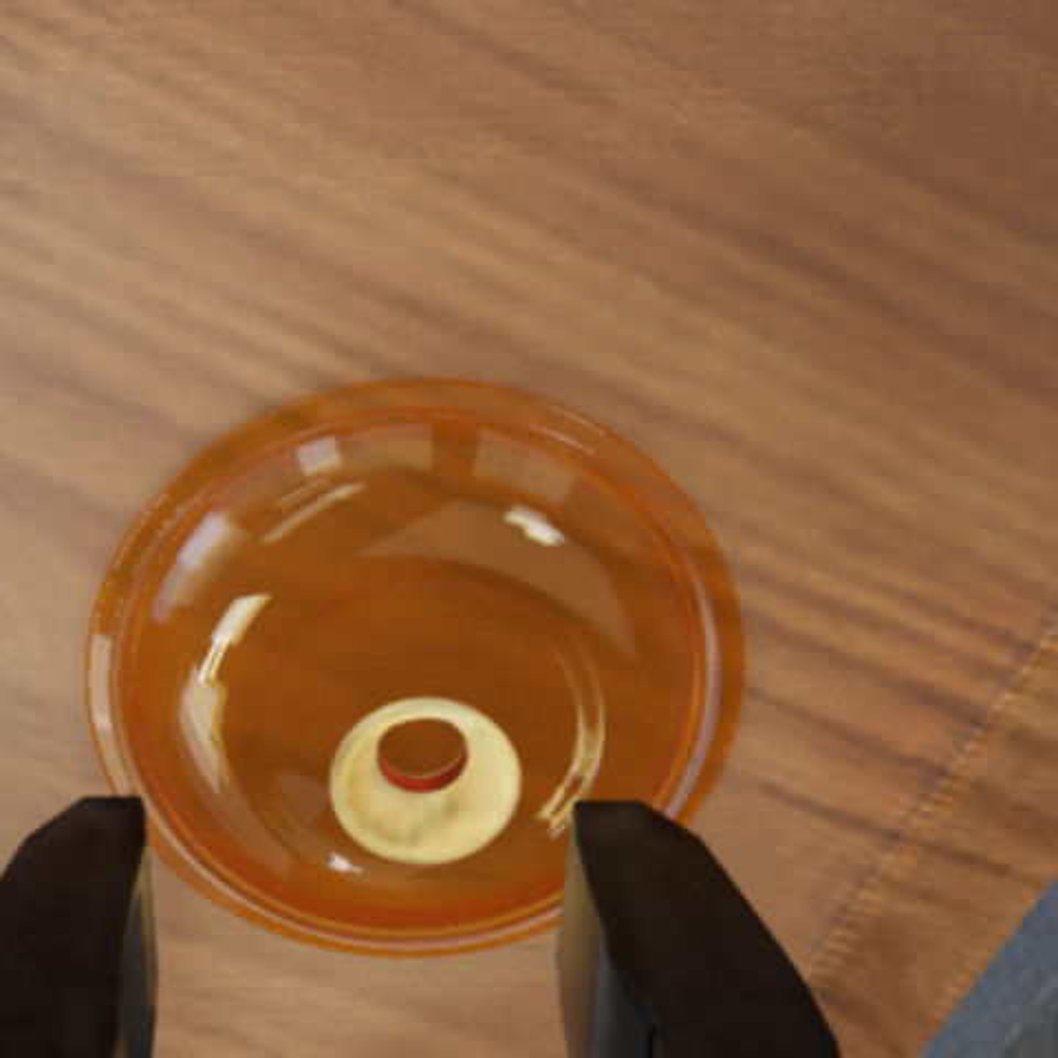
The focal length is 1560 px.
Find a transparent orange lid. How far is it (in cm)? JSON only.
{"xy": [320, 783], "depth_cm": 20.4}
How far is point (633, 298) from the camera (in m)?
0.193
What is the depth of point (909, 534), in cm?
20.7
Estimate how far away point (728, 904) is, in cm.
13.8
